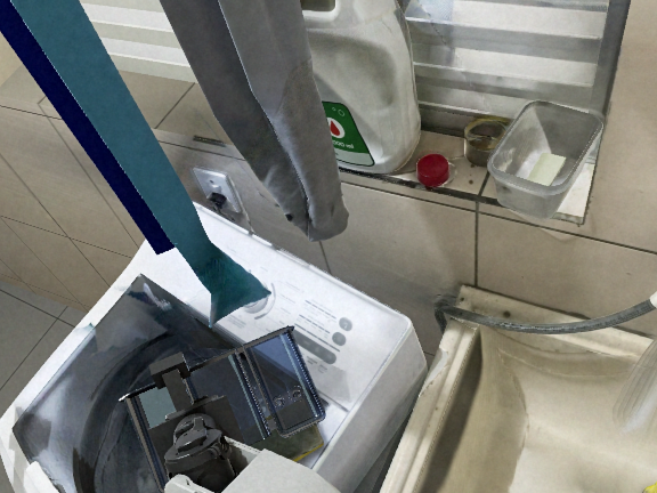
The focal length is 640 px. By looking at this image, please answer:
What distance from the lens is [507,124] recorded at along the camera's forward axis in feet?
3.236

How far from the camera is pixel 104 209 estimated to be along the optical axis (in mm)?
1582

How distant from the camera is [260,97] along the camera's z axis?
669 millimetres

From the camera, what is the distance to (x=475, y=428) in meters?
1.216

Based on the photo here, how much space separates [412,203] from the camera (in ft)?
3.365

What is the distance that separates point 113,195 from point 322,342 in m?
0.726

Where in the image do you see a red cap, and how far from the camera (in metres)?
(431, 164), 0.981 metres

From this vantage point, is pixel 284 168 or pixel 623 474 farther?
pixel 623 474

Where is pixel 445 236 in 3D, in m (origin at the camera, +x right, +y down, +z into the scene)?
(0.193, -0.016, 1.060)

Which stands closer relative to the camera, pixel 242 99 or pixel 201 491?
pixel 201 491

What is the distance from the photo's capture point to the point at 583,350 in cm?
107.4

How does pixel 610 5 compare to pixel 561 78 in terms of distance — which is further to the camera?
pixel 561 78

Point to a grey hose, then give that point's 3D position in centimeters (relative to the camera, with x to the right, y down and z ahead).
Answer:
(589,328), at (38.9, 12.2, 96.2)

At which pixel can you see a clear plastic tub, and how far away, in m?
(528,197), 0.872 m

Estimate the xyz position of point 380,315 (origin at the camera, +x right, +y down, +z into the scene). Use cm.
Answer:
(8.3, 11.1, 102.5)

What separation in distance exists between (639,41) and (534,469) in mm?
851

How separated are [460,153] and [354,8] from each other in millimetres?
319

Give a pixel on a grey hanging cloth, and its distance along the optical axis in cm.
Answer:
(293, 147), 76.1 cm

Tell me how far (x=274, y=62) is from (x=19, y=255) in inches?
75.01

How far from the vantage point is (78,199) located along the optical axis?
1602 millimetres

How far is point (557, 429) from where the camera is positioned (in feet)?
4.084

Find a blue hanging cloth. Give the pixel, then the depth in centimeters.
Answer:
(84, 73), 52.8 centimeters
